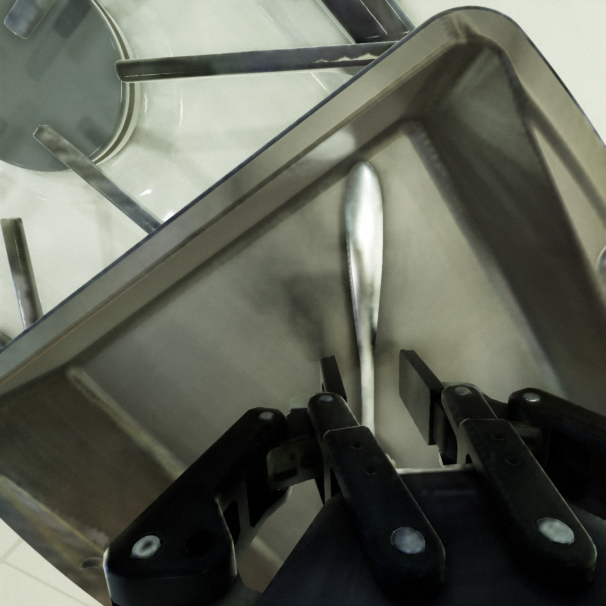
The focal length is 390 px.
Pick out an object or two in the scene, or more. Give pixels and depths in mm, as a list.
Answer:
- utensil (369, 195): 150 mm

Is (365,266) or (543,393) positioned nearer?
(543,393)

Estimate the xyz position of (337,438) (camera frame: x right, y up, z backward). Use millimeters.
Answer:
(8, -33, -95)

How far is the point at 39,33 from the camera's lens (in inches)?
6.04

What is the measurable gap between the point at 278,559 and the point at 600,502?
0.181 metres

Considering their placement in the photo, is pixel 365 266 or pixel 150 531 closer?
pixel 150 531

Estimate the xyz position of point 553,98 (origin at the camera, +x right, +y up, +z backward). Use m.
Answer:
(0.065, 0.053, -0.102)

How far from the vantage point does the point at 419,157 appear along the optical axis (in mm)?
151

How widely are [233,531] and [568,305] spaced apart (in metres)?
0.134

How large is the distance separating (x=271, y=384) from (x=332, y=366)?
0.043 meters

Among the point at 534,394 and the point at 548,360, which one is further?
the point at 548,360

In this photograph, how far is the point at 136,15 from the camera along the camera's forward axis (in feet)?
0.579

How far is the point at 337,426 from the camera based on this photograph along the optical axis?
0.349 ft

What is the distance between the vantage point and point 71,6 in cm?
15.1

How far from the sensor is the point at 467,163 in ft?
0.450

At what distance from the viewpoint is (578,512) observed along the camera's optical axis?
0.079m

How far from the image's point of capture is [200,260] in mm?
150

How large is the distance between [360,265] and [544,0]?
0.133 meters
